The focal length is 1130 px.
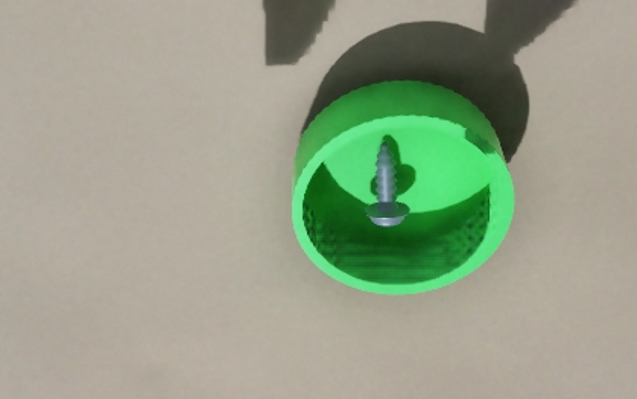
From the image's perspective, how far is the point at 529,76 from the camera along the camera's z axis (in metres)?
0.171

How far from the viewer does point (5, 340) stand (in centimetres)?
20.0

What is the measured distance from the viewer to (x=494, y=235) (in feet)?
0.566

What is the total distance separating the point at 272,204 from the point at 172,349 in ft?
0.121

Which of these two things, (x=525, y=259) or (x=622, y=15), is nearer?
(x=622, y=15)

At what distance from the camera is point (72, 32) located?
0.538 feet

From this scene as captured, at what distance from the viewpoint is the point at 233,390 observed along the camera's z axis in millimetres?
208

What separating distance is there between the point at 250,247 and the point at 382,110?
0.130 ft

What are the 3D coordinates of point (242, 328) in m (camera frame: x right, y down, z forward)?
(-0.013, 0.023, 0.199)

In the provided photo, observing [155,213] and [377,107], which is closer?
[377,107]

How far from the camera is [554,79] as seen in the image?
171mm

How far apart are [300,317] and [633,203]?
0.059 meters

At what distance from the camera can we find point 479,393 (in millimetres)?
211

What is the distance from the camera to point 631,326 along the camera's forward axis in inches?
7.93

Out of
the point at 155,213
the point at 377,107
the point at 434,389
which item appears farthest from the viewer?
the point at 434,389

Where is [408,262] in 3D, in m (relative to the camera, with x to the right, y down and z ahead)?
(0.014, 0.010, 0.183)

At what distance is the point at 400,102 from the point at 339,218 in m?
0.028
